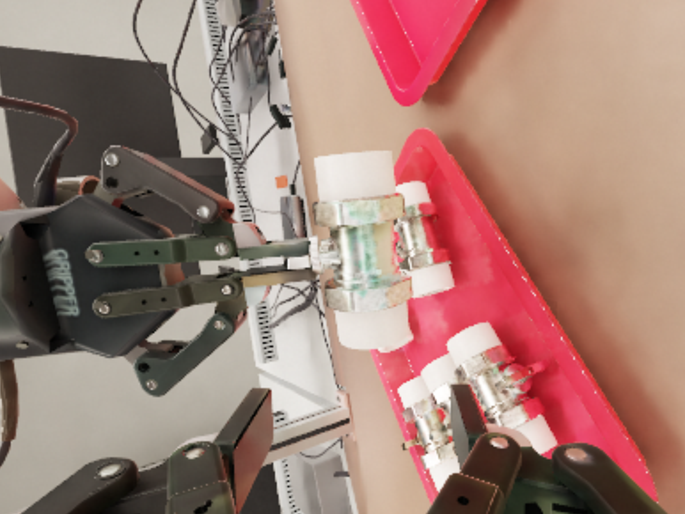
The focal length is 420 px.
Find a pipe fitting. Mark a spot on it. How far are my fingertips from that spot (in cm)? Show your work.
Where the fingertips would meet: at (366, 406), depth ~ 16.1 cm
Pipe fitting: at (354, 241), depth ~ 21.4 cm
Forward = object depth - fingertip depth = 21.4 - 16.1 = 5.3 cm
Right of the fingertips ~ -1.1 cm
Down from the fingertips ~ -6.6 cm
Total distance = sqrt(forward**2 + right**2 + down**2) = sqrt(5.3**2 + (-1.1)**2 + (-6.6)**2) = 8.5 cm
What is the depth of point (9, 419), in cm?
22.2
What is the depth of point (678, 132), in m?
0.224
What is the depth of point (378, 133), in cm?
48.4
